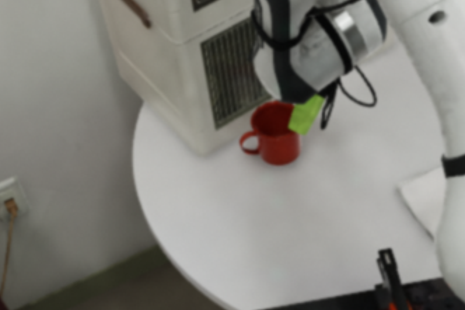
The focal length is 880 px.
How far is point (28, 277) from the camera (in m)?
2.15
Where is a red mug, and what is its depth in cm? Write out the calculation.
Location: (269, 143)
Endpoints: (270, 102), (270, 163)
Apparent size = 163 - 102 = 61 px
Actual size ≈ 10.8 cm
Distance from the camera = focal length × actual size / apparent size = 880 × 10.8 / 61 = 155.8 cm
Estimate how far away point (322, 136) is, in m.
1.61
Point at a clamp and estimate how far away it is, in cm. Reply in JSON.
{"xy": [388, 267], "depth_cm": 111.1}
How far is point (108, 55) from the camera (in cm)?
179.7
